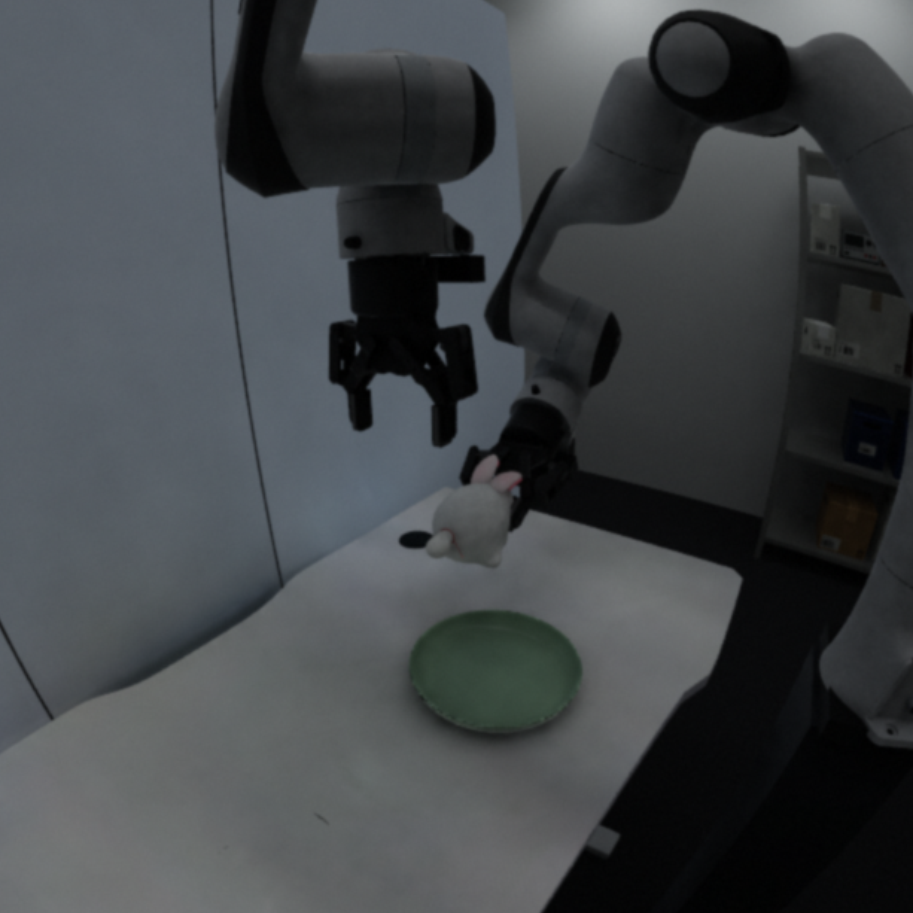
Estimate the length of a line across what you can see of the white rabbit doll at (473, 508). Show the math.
Actual size ≈ 7.8 cm
Edge pixels: (442, 501), (509, 517)
Size in pixels = sqrt((509 - 442)^2 + (517 - 501)^2) = 69 px
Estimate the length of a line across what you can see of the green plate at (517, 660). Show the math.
Actual size ≈ 19.9 cm
Edge pixels: (409, 670), (581, 670)
Size in pixels = 581 - 409 = 172 px
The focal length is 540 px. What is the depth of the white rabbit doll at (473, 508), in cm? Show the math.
Distance from the camera = focal length * actual size / size in pixels = 540 * 7.8 / 69 = 61.0 cm
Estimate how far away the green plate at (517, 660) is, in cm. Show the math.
Distance from the camera = focal length * actual size / size in pixels = 540 * 19.9 / 172 = 62.5 cm
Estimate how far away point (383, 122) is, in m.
0.250
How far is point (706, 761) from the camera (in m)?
1.228
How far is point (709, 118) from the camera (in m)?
0.290
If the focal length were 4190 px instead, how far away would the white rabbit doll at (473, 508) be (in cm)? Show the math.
Distance from the camera = focal length * actual size / size in pixels = 4190 * 7.8 / 69 = 473.7 cm
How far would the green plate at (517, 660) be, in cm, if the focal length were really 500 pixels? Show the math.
Distance from the camera = focal length * actual size / size in pixels = 500 * 19.9 / 172 = 57.8 cm
